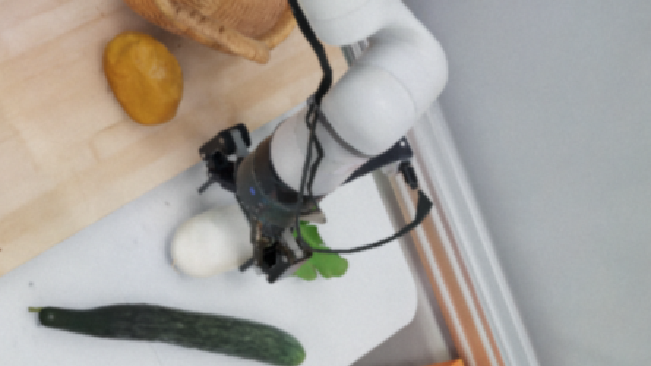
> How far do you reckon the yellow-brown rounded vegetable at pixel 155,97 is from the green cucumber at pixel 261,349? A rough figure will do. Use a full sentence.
As the crow flies, the yellow-brown rounded vegetable at pixel 155,97 to the green cucumber at pixel 261,349 is 27 centimeters.
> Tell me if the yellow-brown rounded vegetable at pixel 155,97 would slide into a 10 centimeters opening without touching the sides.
Yes.
